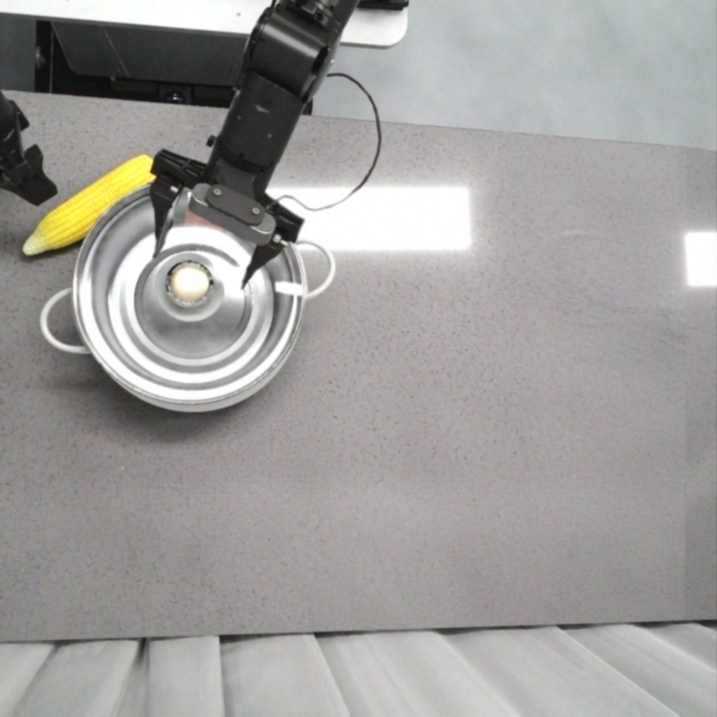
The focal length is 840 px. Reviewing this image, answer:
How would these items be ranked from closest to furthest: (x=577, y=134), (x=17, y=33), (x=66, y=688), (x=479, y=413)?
(x=66, y=688) → (x=479, y=413) → (x=17, y=33) → (x=577, y=134)

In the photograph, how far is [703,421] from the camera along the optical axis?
110.8 centimetres

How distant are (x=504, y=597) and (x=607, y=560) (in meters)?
0.144

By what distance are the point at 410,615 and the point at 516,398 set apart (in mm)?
299

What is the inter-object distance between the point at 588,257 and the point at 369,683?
59.1cm

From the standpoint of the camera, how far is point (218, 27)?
112.4cm

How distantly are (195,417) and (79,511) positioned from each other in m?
0.169

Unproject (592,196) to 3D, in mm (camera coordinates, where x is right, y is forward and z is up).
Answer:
(304, 1097, 211)

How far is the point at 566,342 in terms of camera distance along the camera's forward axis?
108.1cm

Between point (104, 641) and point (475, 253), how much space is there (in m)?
0.647

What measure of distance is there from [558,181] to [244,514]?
57.9 centimetres

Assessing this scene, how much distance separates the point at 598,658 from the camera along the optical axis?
0.942 metres

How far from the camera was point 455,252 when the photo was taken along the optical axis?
1.062 meters

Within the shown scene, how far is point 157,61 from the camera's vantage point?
1602 millimetres

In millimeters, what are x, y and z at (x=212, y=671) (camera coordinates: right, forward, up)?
(-149, 861, -320)

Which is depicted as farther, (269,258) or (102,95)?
(102,95)

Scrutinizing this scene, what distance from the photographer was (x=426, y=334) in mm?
1050

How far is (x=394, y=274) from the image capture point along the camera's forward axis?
1047mm

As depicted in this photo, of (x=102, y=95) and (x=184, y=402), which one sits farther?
(x=102, y=95)

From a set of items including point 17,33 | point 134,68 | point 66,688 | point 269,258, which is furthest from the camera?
point 17,33

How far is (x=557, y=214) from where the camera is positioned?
3.567 feet

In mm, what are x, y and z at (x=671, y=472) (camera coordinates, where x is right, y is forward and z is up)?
(408, 1097, -148)

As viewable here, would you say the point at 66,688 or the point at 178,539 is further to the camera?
the point at 178,539
